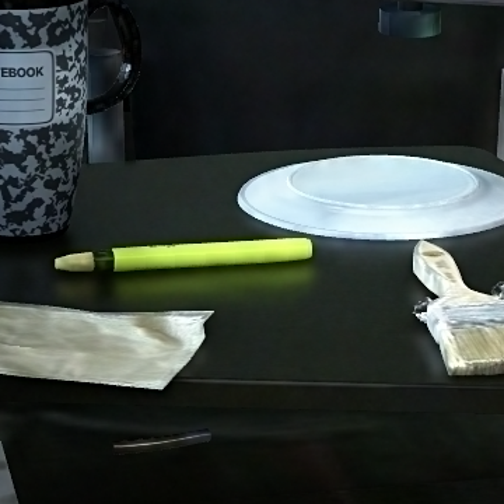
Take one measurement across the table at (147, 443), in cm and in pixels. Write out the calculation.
Physical span ~ 5.6 cm
Edges: (112, 449), (211, 435)
Span in pixels = sqrt((211 - 112)**2 + (449 - 435)**2) = 100 px
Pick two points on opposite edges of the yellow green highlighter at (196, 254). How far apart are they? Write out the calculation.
Physical span ~ 12.1 cm
Edges: (115, 259), (312, 248)
Span in pixels = sqrt((312 - 115)**2 + (259 - 248)**2) = 197 px
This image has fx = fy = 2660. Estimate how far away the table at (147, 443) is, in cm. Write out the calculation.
Distance from the camera = focal length * physical span / span in pixels = 2660 * 5.6 / 100 = 149.0 cm
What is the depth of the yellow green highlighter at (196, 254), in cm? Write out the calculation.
Distance from the camera = focal length * physical span / span in pixels = 2660 * 12.1 / 197 = 163.4 cm
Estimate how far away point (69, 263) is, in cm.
158.1
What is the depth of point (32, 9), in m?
1.589
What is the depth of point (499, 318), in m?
1.479
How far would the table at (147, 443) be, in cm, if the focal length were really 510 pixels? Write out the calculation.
Distance from the camera = focal length * physical span / span in pixels = 510 * 5.6 / 100 = 28.6 cm
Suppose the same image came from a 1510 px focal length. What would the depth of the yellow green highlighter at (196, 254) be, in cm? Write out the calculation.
Distance from the camera = focal length * physical span / span in pixels = 1510 * 12.1 / 197 = 92.7 cm
